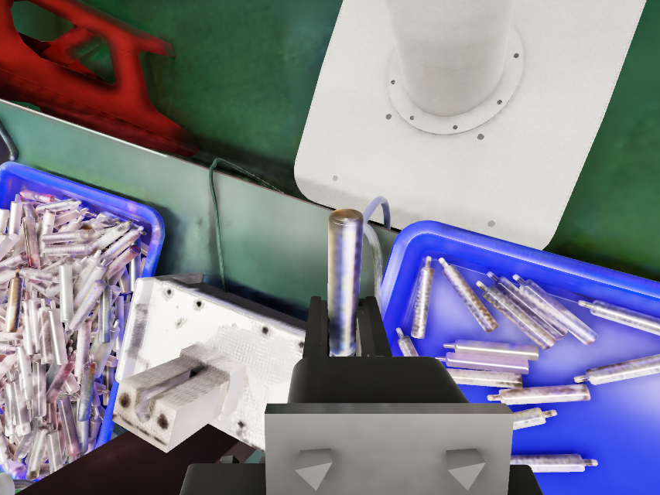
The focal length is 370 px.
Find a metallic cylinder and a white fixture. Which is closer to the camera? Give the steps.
Metallic cylinder: at (341, 231), depth ≈ 10.7 cm
White fixture: at (215, 380), depth ≈ 26.0 cm
Depths: 10.7 < 26.0
Closer: metallic cylinder
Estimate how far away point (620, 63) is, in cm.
63.2
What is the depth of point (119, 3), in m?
1.443
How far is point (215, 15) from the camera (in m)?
1.293
